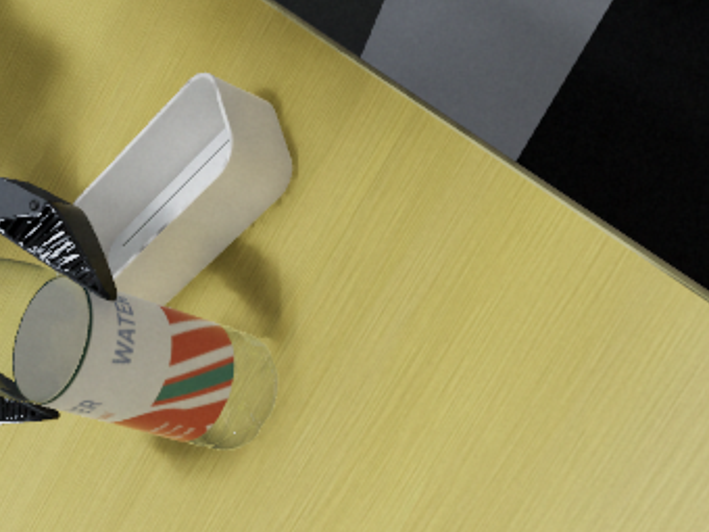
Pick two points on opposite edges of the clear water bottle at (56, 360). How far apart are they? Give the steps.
True size ≈ 6.0 cm
Edge pixels: (45, 406), (76, 284)
Size in pixels = sqrt((76 - 45)^2 + (406 - 284)^2) = 126 px
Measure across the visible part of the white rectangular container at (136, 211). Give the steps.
True size ≈ 8.6 cm
Edge pixels: (133, 137), (235, 239)
Size in pixels = sqrt((235 - 133)^2 + (239 - 137)^2) = 144 px
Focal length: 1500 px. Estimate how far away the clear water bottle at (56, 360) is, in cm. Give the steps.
Distance from the camera = focal length * true size / size in pixels = 1500 * 6.0 / 126 = 71.4 cm
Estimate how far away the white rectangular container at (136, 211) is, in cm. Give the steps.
Distance from the camera = focal length * true size / size in pixels = 1500 * 8.6 / 144 = 89.6 cm
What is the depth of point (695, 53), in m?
1.202
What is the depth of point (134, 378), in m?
0.720
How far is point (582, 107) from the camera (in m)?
1.275
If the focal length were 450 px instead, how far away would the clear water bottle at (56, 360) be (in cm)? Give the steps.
Distance from the camera = focal length * true size / size in pixels = 450 * 6.0 / 126 = 21.4 cm
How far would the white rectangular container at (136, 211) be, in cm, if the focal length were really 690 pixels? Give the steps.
Distance from the camera = focal length * true size / size in pixels = 690 * 8.6 / 144 = 41.2 cm
